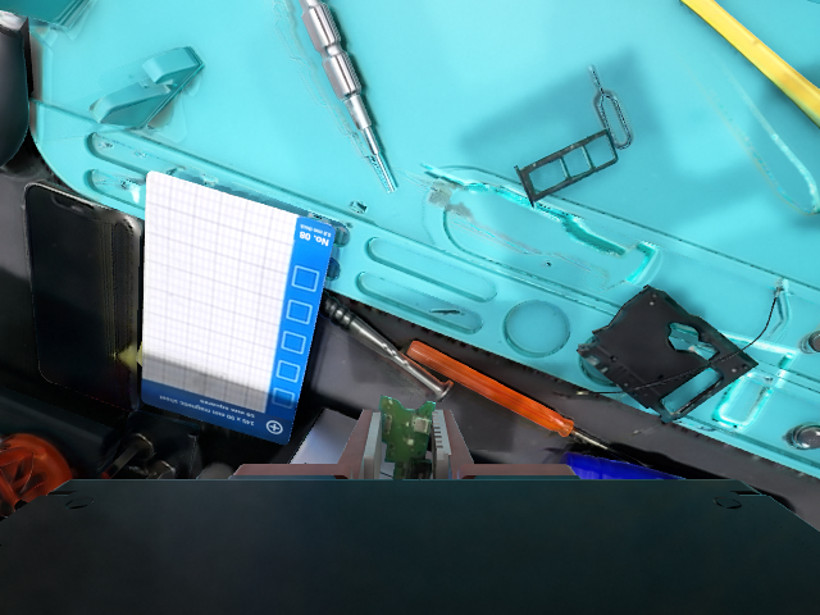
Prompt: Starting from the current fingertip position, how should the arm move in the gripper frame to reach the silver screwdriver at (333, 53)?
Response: Approximately 0.031 m left, 0.149 m up and 0.049 m forward.

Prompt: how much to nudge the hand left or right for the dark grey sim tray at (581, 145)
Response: Best guess: 0.074 m right.

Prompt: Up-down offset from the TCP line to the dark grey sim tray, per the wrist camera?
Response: 0.111 m up in the wrist view.

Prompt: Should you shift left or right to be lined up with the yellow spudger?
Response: From what I can see, right.

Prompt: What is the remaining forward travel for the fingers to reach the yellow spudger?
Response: 0.022 m more.

